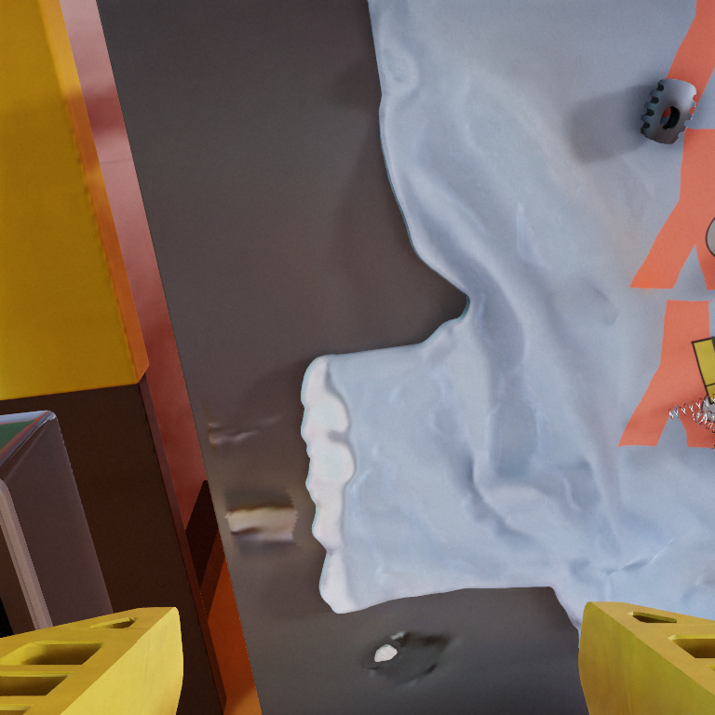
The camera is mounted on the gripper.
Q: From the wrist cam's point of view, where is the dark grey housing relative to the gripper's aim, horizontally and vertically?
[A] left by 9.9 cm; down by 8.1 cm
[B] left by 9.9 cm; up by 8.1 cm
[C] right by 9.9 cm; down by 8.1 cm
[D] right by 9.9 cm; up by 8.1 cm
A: [D]
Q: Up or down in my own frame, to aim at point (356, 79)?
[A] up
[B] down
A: [A]
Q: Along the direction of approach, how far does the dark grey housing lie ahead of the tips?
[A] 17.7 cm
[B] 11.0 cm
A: [A]
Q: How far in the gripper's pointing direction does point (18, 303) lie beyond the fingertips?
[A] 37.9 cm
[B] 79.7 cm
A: [A]
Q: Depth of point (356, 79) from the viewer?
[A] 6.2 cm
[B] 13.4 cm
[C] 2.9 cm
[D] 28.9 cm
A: [D]
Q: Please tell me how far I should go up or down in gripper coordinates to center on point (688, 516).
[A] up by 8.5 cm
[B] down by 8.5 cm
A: [B]
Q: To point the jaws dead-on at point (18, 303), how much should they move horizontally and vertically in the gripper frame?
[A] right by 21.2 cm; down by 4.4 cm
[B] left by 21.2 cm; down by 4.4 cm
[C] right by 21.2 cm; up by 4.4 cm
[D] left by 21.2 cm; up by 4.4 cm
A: [B]
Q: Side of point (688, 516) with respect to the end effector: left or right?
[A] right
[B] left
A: [A]
